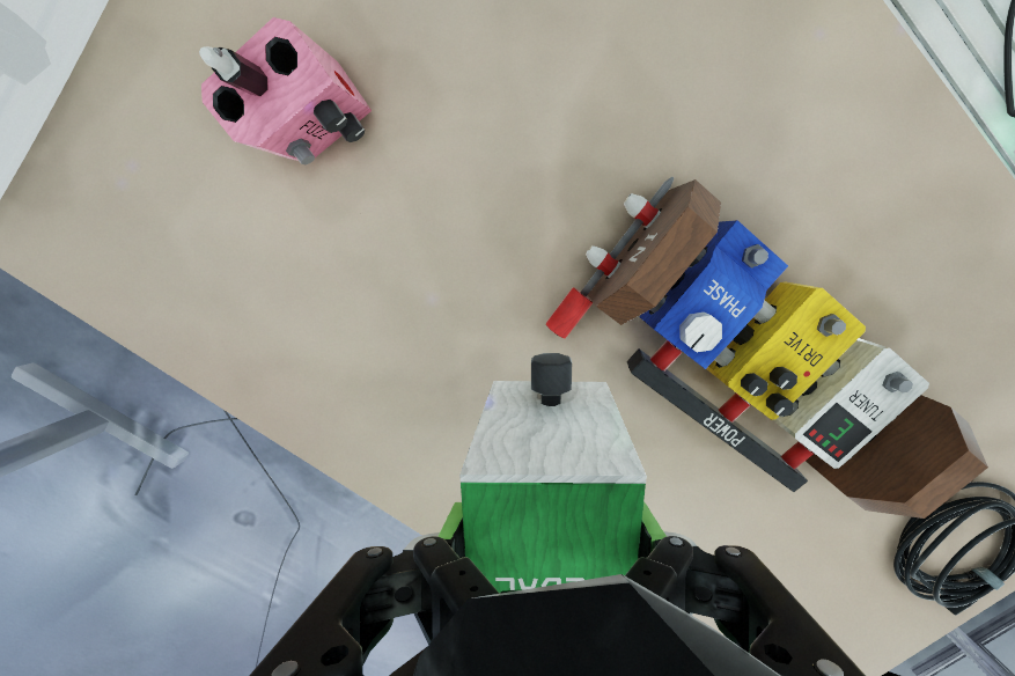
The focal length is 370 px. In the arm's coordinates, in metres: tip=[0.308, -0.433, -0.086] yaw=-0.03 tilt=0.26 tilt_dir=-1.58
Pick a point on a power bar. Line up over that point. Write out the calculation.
Power bar: at (748, 446)
Spot straight below the gripper: (550, 504)
Error right in the image ~ 0.164 m
Error up in the image ~ -0.029 m, ignoring height (the point only appears above the landing spot because of the viewpoint)
Image right, in the arm's axes = (cos(yaw), sin(yaw)) = (cos(-0.03), sin(-0.03)) = (1.000, -0.030)
Image up, in the arm's axes = (-sin(yaw), cos(yaw)) = (0.030, 1.000)
Move = error right * image right + error up * image up = 0.164 * (1.000, -0.030) + (-0.029) * (0.030, 1.000) = (0.163, -0.034) m
Goal = tip + move = (0.308, -0.433) + (0.163, -0.034) = (0.471, -0.467) m
Length of the move = sqrt(0.163**2 + (-0.034)**2) = 0.167 m
Lined up to begin with (within 0.02 m)? 0.167 >= 0.02, so no
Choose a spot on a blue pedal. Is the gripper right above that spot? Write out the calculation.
Blue pedal: at (727, 308)
Spot straight below the gripper: (550, 504)
Error right in the image ~ 0.130 m
Error up in the image ~ 0.086 m
Image right, in the arm's axes = (cos(yaw), sin(yaw)) = (cos(-0.03), sin(-0.03)) = (1.000, -0.030)
Image up, in the arm's axes = (-sin(yaw), cos(yaw)) = (0.030, 1.000)
Move = error right * image right + error up * image up = 0.130 * (1.000, -0.030) + 0.086 * (0.030, 1.000) = (0.133, 0.082) m
Goal = tip + move = (0.308, -0.433) + (0.133, 0.082) = (0.441, -0.351) m
Length of the move = sqrt(0.133**2 + 0.082**2) = 0.156 m
Lined up (within 0.02 m)? 0.156 >= 0.02, so no
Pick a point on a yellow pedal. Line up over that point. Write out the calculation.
Yellow pedal: at (774, 375)
Spot straight below the gripper: (550, 504)
Error right in the image ~ 0.170 m
Error up in the image ~ 0.036 m
Image right, in the arm's axes = (cos(yaw), sin(yaw)) = (cos(-0.03), sin(-0.03)) = (1.000, -0.030)
Image up, in the arm's axes = (-sin(yaw), cos(yaw)) = (0.030, 1.000)
Move = error right * image right + error up * image up = 0.170 * (1.000, -0.030) + 0.036 * (0.030, 1.000) = (0.171, 0.031) m
Goal = tip + move = (0.308, -0.433) + (0.171, 0.031) = (0.479, -0.402) m
Length of the move = sqrt(0.171**2 + 0.031**2) = 0.174 m
Lined up to begin with (within 0.02 m)? 0.174 >= 0.02, so no
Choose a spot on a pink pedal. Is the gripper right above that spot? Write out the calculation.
Pink pedal: at (285, 104)
Spot straight below the gripper: (550, 504)
Error right in the image ~ -0.167 m
Error up in the image ~ 0.215 m
Image right, in the arm's axes = (cos(yaw), sin(yaw)) = (cos(-0.03), sin(-0.03)) = (1.000, -0.030)
Image up, in the arm's axes = (-sin(yaw), cos(yaw)) = (0.030, 1.000)
Move = error right * image right + error up * image up = -0.167 * (1.000, -0.030) + 0.215 * (0.030, 1.000) = (-0.161, 0.220) m
Goal = tip + move = (0.308, -0.433) + (-0.161, 0.220) = (0.147, -0.213) m
Length of the move = sqrt((-0.161)**2 + 0.220**2) = 0.273 m
Lined up (within 0.02 m)? 0.273 >= 0.02, so no
